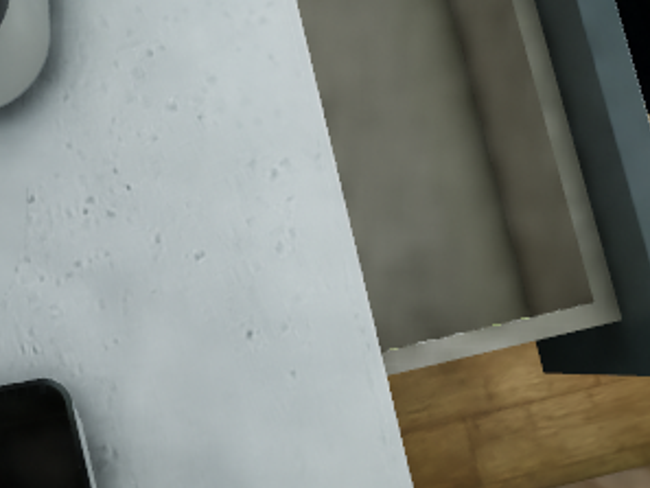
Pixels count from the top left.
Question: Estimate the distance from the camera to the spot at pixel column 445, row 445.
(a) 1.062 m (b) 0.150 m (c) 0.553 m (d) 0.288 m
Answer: a

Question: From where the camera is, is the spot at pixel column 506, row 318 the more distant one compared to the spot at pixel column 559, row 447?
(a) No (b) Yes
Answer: a

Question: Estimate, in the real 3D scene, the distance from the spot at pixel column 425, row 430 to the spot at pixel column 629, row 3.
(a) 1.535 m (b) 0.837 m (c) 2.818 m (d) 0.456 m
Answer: b

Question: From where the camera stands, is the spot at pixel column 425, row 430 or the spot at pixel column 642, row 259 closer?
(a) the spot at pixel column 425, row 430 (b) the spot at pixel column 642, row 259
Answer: b

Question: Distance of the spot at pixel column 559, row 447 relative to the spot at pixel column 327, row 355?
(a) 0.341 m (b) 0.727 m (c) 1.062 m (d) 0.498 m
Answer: c

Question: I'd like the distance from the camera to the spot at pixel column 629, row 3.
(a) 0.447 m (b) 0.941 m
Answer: a

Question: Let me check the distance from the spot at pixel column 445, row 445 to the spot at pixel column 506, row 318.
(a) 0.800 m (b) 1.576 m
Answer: a

